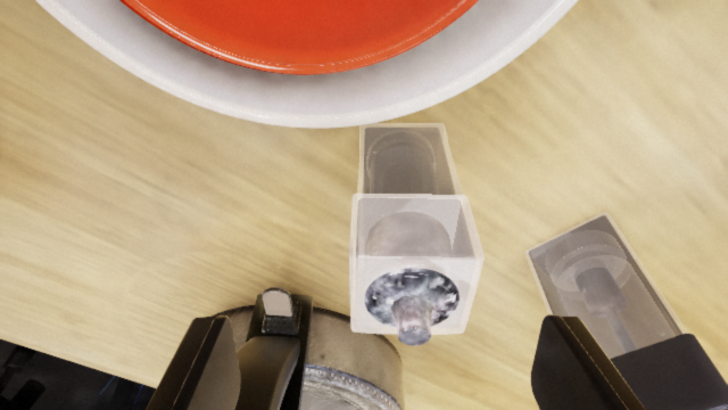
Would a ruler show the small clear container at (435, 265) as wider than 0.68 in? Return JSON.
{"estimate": true}
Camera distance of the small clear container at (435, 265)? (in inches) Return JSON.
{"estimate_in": 4.6}
